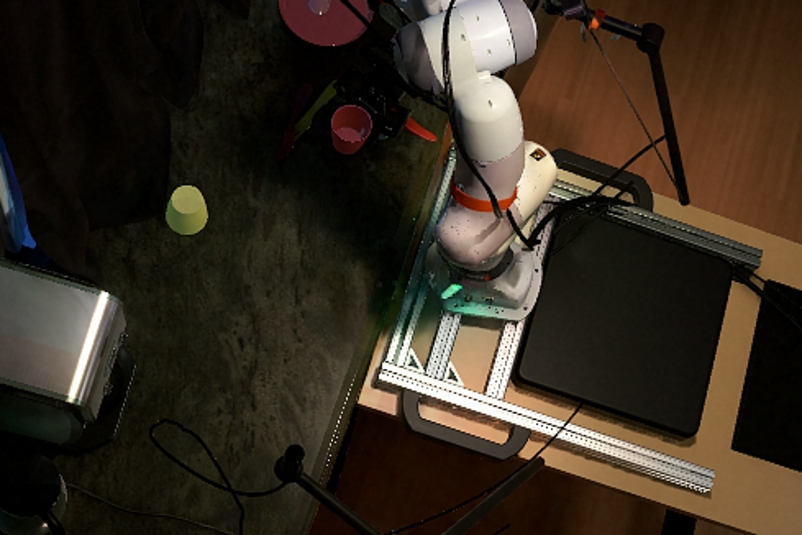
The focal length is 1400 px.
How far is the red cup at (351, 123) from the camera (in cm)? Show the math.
Physical size: about 9.2 cm
Opposite edges: (351, 105), (351, 153)
Size in pixels = 153 - 105 = 48 px
Depth = focal length * physical size / size in pixels = 1400 * 9.2 / 48 = 268.3 cm
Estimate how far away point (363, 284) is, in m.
2.61
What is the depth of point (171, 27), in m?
2.61
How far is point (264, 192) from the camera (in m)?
2.63
